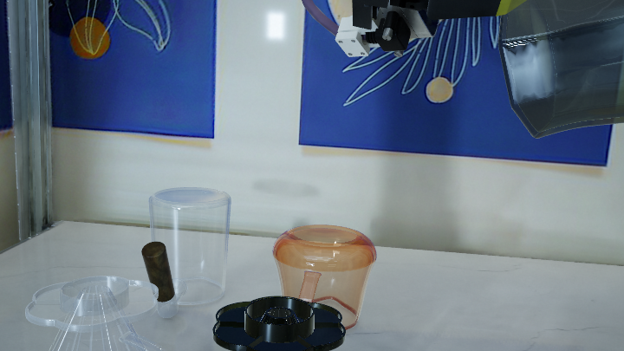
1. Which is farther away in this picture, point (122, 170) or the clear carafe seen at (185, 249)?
Depth comparison of point (122, 170) and the clear carafe seen at (185, 249): the farther is point (122, 170).
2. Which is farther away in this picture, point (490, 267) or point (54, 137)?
Depth comparison of point (490, 267) and point (54, 137): the farther is point (54, 137).
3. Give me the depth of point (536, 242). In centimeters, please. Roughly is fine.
The z-distance from the camera to point (536, 242) is 89 centimetres.
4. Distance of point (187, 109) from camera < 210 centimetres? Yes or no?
Yes
